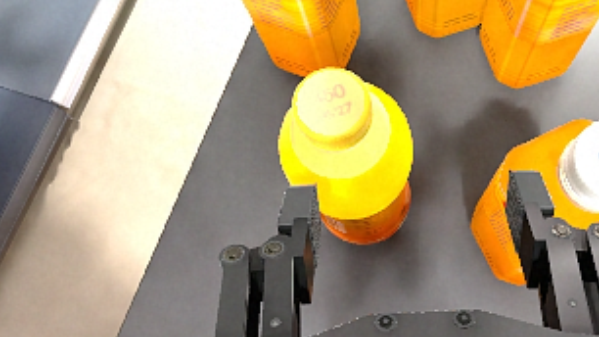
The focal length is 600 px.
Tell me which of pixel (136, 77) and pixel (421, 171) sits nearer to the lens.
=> Pixel (421, 171).
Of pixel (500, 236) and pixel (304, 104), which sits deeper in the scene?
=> Pixel (500, 236).
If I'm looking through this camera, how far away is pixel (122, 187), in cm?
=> 128.8 centimeters.
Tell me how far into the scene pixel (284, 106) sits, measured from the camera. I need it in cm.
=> 46.2 centimeters.
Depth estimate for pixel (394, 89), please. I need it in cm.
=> 45.0 centimeters.
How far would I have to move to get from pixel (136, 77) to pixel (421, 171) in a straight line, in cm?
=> 103.1 centimeters.
